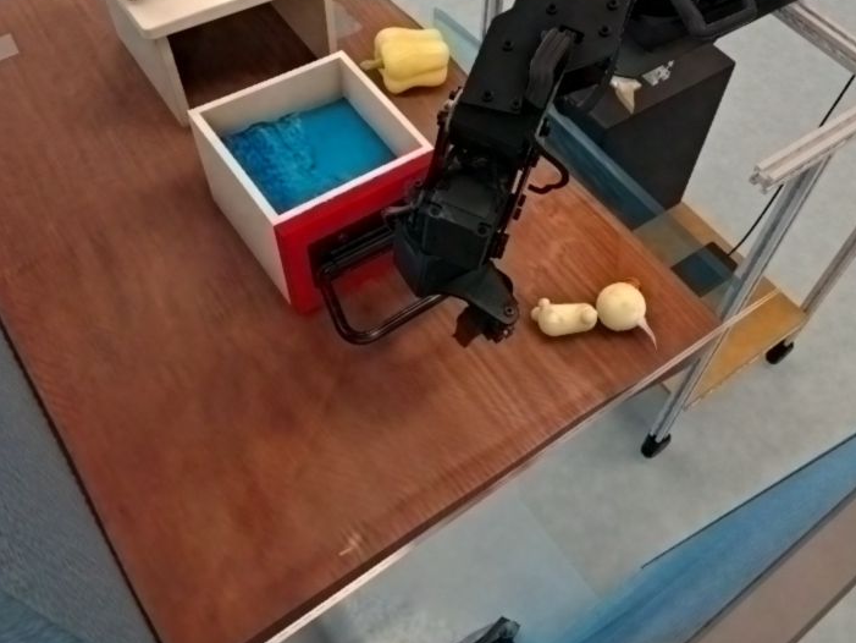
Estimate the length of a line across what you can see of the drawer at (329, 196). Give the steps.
Real size: about 14.1 cm
Opposite edges: (248, 246), (424, 139)
Size in the image = sqrt((424 - 248)^2 + (246 - 139)^2) = 206 px
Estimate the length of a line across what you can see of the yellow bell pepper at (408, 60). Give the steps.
Real size: about 5.9 cm
Opposite edges: (374, 60), (447, 60)
Size in the image = 447 - 374 = 73 px
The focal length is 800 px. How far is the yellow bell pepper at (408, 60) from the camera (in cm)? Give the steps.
Depth = focal length * real size / size in the image = 800 * 5.9 / 73 = 64.7 cm
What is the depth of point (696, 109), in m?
1.145
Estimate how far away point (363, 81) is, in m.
0.542
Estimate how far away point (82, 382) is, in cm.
49.3
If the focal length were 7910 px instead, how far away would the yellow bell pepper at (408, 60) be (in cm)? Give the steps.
Depth = focal length * real size / size in the image = 7910 * 5.9 / 73 = 639.3 cm
